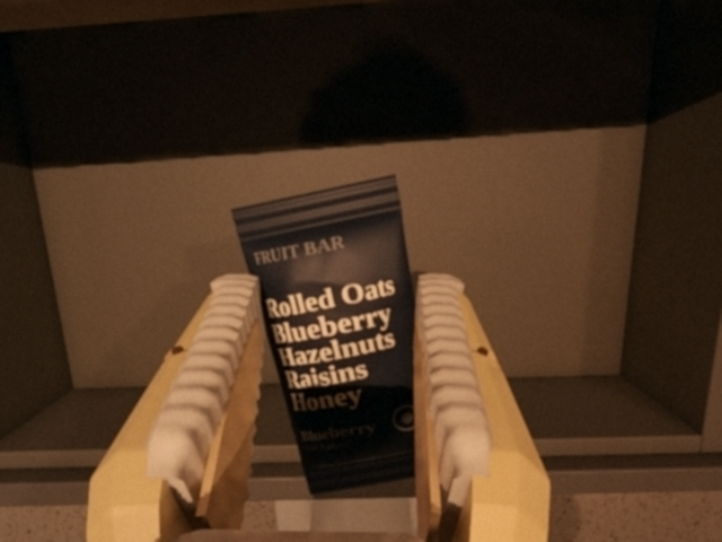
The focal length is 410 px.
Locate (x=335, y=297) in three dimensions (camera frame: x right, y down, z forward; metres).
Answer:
(-0.009, 0.010, 0.148)

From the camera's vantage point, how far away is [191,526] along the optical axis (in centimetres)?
9.0

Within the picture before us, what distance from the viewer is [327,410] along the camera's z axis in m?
0.16

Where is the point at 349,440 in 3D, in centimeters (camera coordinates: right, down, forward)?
(-0.5, 6.8, 16.3)

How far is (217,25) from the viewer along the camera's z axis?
307 mm

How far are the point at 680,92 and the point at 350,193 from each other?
0.928 feet

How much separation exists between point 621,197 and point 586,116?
7.1 centimetres

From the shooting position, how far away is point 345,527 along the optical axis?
60.6 centimetres

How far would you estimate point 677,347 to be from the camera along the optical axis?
11.59 inches

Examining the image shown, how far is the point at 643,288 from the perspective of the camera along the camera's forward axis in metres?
0.33

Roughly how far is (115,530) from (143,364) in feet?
1.08

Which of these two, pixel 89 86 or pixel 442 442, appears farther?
pixel 89 86

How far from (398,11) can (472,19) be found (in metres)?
0.06

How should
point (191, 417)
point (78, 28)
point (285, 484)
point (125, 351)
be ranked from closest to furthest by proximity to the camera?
point (191, 417) → point (285, 484) → point (78, 28) → point (125, 351)

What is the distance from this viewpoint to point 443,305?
0.411 feet

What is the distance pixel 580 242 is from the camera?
339 millimetres

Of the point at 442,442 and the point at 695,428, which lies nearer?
the point at 442,442
